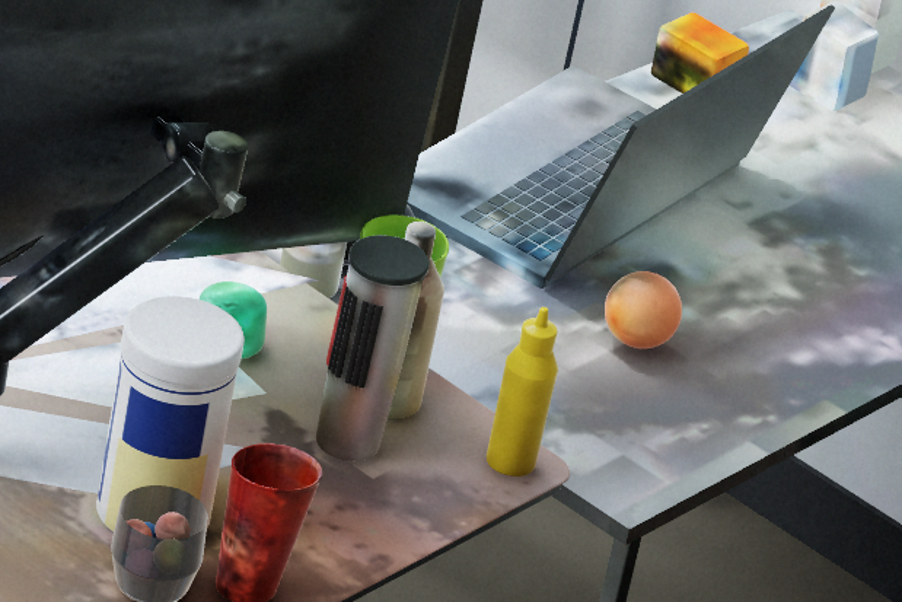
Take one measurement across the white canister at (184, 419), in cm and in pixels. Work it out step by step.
Physical size ~ 10.5 cm
Edge pixels: (112, 408), (226, 426)
Size in the image = sqrt((226 - 112)**2 + (426 - 408)**2) = 115 px
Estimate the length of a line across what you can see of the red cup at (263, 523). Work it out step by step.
Physical size ~ 7.0 cm
Edge pixels: (224, 518), (301, 529)
Size in the image = sqrt((301 - 224)**2 + (529 - 518)**2) = 78 px
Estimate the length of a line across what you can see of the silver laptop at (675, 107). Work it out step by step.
Physical size ~ 47.6 cm
Edge pixels: (450, 239), (828, 19)
Size in the image = sqrt((828 - 450)**2 + (239 - 19)**2) = 437 px
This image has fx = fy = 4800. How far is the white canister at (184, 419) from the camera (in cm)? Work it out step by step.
Depth = focal length * physical size / size in the image = 4800 * 10.5 / 115 = 438.3 cm
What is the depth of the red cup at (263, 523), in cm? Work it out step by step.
Depth = focal length * physical size / size in the image = 4800 * 7.0 / 78 = 430.8 cm
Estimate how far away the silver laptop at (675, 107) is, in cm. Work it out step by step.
Depth = focal length * physical size / size in the image = 4800 * 47.6 / 437 = 522.8 cm
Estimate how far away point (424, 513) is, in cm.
451.1
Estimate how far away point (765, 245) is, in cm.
517.2
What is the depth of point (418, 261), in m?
4.481
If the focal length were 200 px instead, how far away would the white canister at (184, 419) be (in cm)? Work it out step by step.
Depth = focal length * physical size / size in the image = 200 * 10.5 / 115 = 18.3 cm
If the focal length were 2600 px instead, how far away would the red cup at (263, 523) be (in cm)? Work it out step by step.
Depth = focal length * physical size / size in the image = 2600 * 7.0 / 78 = 233.3 cm
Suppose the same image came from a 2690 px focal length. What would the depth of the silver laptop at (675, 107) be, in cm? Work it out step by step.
Depth = focal length * physical size / size in the image = 2690 * 47.6 / 437 = 293.0 cm
